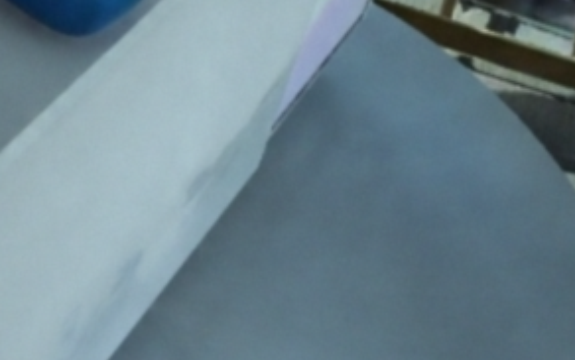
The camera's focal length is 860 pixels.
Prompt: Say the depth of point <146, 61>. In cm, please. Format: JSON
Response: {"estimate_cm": 37.0}

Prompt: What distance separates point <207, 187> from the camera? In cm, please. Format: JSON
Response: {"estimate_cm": 63.8}

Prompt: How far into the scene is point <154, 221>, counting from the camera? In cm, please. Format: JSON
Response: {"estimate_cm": 54.5}

